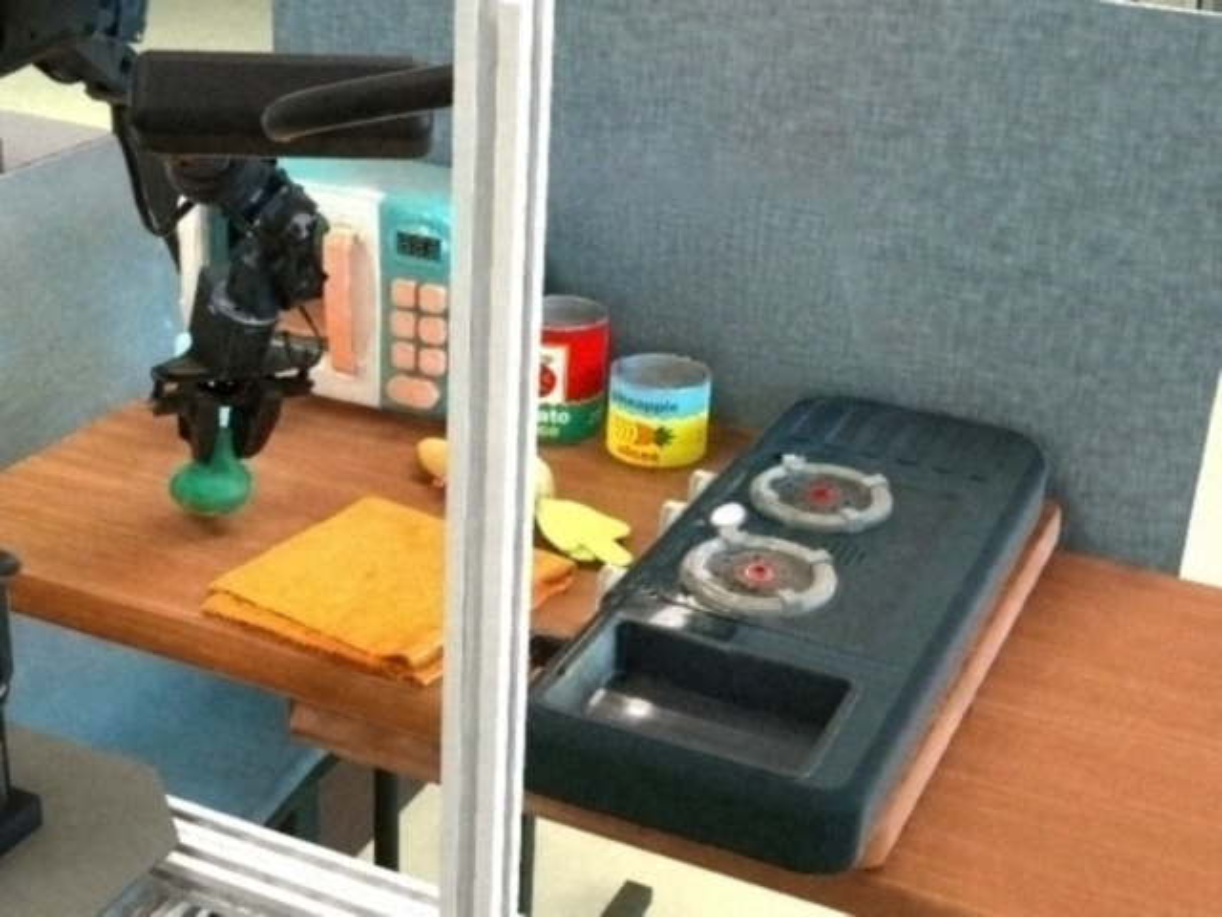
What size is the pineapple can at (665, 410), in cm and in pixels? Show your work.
Actual span ≈ 6.6 cm
Endpoints: (609, 408), (708, 412)
Span in pixels = √((708 - 609)² + (412 - 408)²) = 99 px
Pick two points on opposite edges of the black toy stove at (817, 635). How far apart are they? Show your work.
Actual span ≈ 18.4 cm
Endpoints: (649, 547), (942, 701)
Span in pixels = √((942 - 649)² + (701 - 547)²) = 331 px
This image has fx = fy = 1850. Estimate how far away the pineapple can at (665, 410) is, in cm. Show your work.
Depth = focal length · actual span / span in pixels = 1850 · 6.6 / 99 = 123.3 cm
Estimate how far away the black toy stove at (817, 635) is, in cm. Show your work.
Depth = focal length · actual span / span in pixels = 1850 · 18.4 / 331 = 102.8 cm
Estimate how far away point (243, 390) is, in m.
1.068
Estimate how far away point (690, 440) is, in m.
1.230
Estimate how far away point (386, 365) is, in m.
1.261
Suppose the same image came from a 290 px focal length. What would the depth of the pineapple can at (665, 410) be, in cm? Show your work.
Depth = focal length · actual span / span in pixels = 290 · 6.6 / 99 = 19.3 cm
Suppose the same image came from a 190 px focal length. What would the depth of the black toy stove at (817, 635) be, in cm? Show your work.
Depth = focal length · actual span / span in pixels = 190 · 18.4 / 331 = 10.6 cm
